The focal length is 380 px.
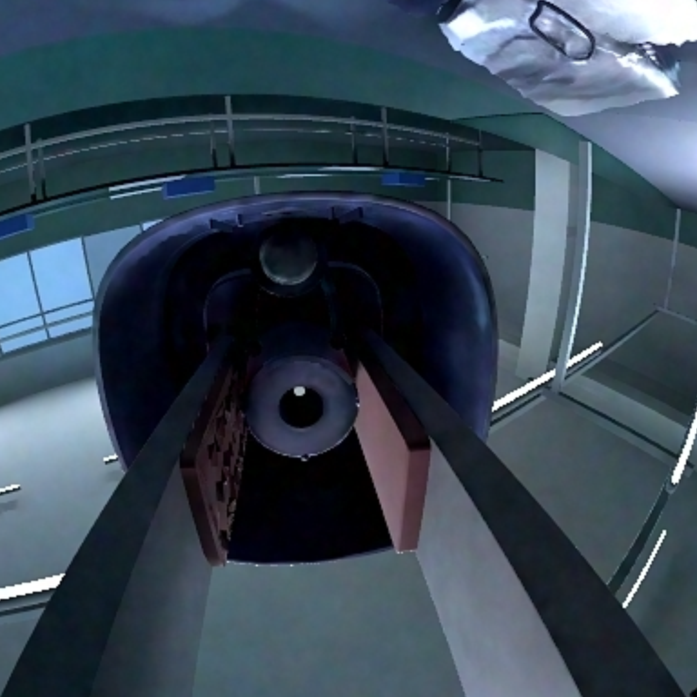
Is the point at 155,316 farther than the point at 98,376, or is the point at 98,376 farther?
the point at 155,316

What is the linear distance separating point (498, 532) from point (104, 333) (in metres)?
0.071

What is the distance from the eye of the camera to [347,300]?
0.315ft

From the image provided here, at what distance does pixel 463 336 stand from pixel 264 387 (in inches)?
1.84

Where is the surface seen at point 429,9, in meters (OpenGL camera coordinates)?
(0.119, 0.435, -0.342)

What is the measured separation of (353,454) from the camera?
0.403 feet

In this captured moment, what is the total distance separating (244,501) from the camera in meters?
0.100

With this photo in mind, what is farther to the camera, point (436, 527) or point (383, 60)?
point (383, 60)

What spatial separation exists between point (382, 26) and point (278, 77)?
0.329m

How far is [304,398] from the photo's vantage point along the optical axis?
8.4 cm

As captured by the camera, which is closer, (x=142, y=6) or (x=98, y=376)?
(x=98, y=376)

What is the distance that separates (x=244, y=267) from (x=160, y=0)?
0.495 metres

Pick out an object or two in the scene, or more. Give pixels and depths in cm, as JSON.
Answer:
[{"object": "plastic sack", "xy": [496, 22], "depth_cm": 30.7}]

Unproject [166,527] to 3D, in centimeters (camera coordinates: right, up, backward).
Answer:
(-1.8, -1.8, -3.2)

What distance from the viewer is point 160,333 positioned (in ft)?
0.321

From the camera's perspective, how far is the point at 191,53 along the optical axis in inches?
18.81

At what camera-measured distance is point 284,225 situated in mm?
78

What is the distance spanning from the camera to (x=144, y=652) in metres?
0.020
